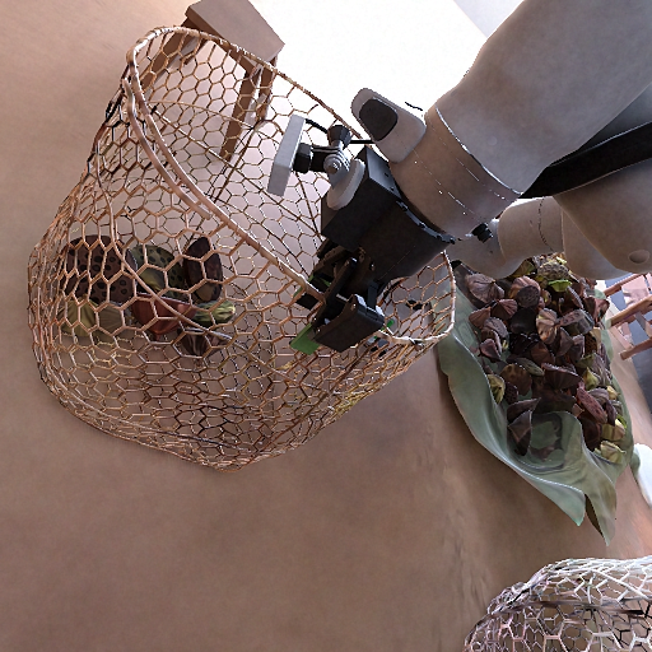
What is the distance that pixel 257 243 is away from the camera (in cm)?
39.9

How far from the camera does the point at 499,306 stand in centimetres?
159.8

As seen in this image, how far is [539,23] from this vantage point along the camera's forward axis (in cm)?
25.1

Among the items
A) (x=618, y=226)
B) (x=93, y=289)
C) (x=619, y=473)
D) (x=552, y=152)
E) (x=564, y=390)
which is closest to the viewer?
(x=552, y=152)

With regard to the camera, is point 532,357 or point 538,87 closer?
point 538,87

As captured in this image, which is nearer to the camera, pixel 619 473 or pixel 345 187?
pixel 345 187

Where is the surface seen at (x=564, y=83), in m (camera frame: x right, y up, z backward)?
(0.129, 0.132, -0.252)

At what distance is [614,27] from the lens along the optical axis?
0.773ft

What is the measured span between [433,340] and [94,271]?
53.3cm

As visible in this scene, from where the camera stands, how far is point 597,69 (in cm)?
24.6

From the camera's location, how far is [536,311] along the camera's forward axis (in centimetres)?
164.4

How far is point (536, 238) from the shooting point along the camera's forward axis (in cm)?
82.2

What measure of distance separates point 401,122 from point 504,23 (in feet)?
0.260

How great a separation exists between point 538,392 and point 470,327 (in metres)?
0.293

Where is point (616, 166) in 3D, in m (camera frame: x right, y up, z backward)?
(0.183, 0.101, -0.292)

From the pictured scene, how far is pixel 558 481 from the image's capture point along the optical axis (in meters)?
1.192

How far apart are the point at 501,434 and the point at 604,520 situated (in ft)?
1.056
